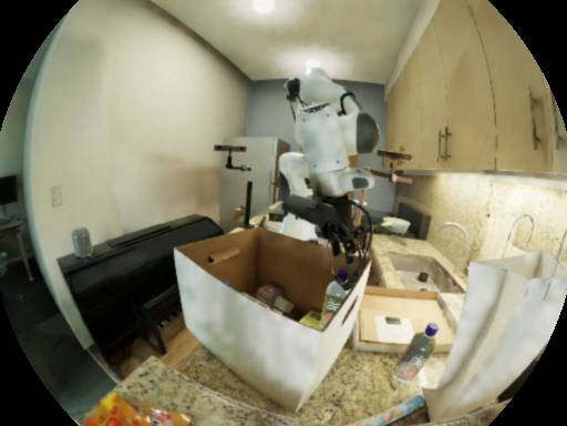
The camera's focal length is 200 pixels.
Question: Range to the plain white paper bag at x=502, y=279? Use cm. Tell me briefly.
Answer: Looks like 17.3 centimeters.

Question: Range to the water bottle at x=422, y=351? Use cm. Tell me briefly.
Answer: Looks like 29.6 centimeters.

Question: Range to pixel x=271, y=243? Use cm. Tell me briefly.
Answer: Looks like 66.2 centimeters.

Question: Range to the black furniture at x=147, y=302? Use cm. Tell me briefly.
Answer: Looks like 99.6 centimeters.

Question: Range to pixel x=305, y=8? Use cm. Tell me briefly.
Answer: Looks like 110.7 centimeters.

